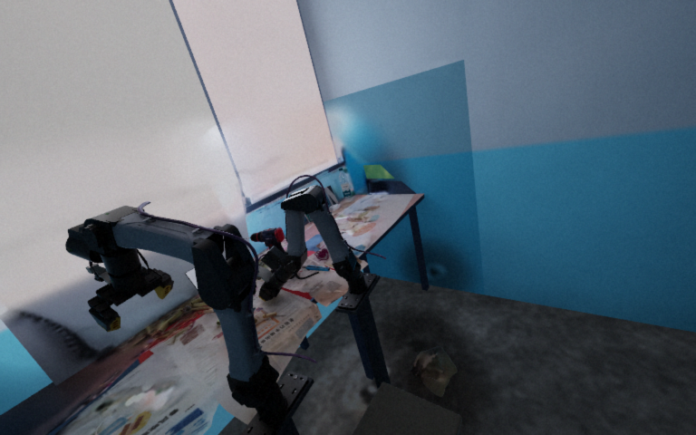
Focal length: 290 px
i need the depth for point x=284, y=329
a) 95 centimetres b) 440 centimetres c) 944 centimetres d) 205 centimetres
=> a) 95 centimetres
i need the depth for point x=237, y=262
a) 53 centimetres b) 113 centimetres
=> a) 53 centimetres
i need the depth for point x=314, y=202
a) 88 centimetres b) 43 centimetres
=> a) 88 centimetres
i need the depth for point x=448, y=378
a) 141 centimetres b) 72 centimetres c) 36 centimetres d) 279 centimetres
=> a) 141 centimetres
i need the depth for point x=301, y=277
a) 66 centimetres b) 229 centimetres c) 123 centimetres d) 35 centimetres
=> c) 123 centimetres
